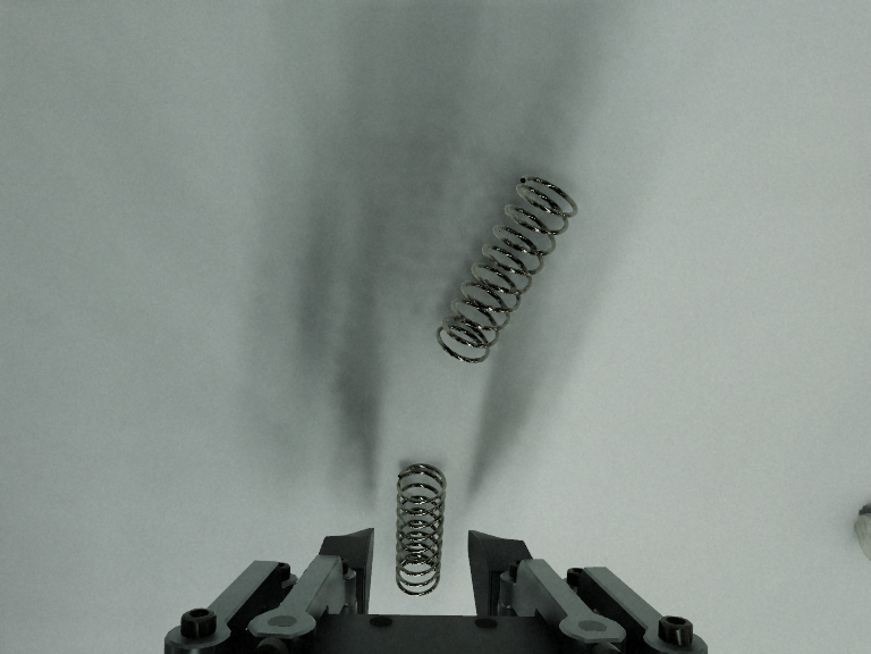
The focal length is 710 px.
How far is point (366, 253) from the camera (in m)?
0.19
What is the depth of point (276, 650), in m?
0.11
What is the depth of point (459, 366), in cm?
21.0
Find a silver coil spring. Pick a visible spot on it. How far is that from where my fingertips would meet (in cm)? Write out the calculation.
Where the fingertips would meet: at (421, 538), depth ~ 23.0 cm
Silver coil spring: at (429, 559), depth ~ 23.7 cm
Forward = object depth - fingertip depth = 23.7 - 23.0 = 0.7 cm
Right of the fingertips ~ 0.3 cm
Down from the fingertips ~ 0.9 cm
Straight-line distance = sqrt(forward**2 + right**2 + down**2) = sqrt(0.7**2 + 0.3**2 + 0.9**2) = 1.2 cm
